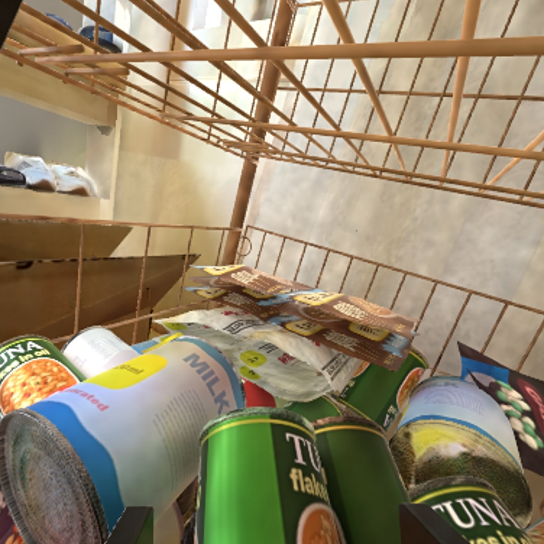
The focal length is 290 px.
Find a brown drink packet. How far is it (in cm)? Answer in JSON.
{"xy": [339, 324], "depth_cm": 24.7}
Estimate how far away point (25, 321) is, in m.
0.381
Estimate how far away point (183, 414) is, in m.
0.136
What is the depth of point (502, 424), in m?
0.206
